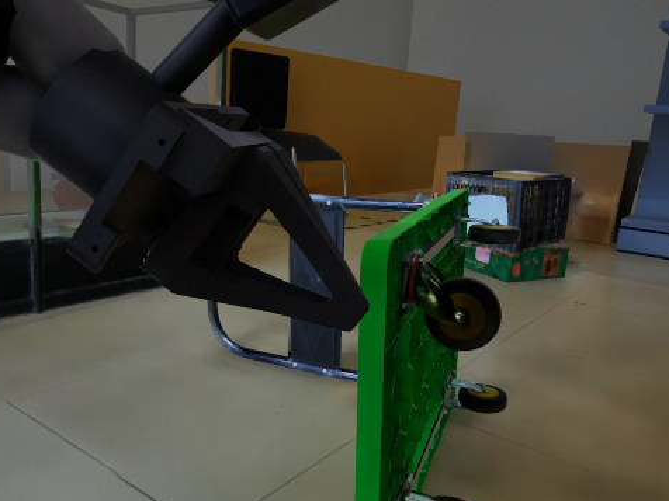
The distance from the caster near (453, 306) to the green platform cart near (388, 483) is 0.239 m.
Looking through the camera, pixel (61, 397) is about 1.257 m away.
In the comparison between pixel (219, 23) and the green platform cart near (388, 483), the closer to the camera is pixel (219, 23).
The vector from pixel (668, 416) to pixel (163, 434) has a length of 1.108 m.
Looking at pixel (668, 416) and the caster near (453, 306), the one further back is pixel (668, 416).
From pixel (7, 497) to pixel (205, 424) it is 0.379 m.
